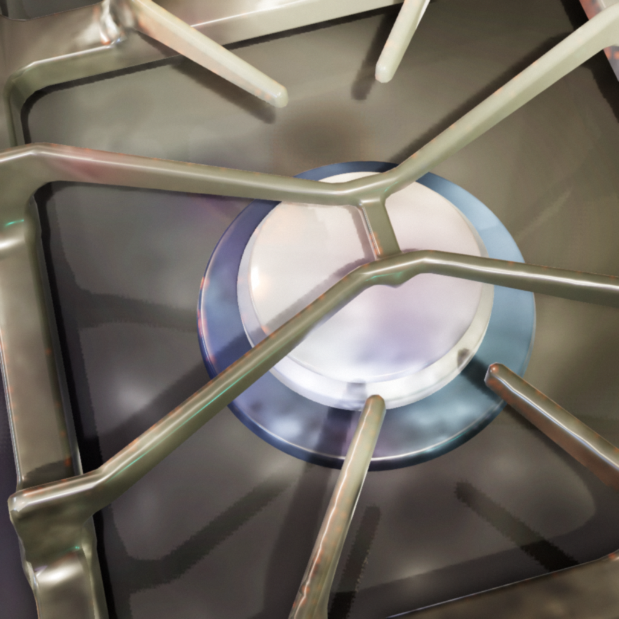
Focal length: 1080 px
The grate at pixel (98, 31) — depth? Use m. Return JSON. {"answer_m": 0.359}
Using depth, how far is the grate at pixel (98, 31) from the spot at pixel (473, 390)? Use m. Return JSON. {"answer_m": 0.170}
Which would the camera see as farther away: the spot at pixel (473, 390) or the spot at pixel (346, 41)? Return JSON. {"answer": "spot at pixel (346, 41)"}
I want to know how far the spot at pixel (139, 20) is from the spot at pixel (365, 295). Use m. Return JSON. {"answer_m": 0.111}
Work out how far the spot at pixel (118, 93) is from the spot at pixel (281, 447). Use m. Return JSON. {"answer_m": 0.145}
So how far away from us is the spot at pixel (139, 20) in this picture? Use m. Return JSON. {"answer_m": 0.331}
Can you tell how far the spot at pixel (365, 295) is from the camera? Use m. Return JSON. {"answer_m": 0.309}
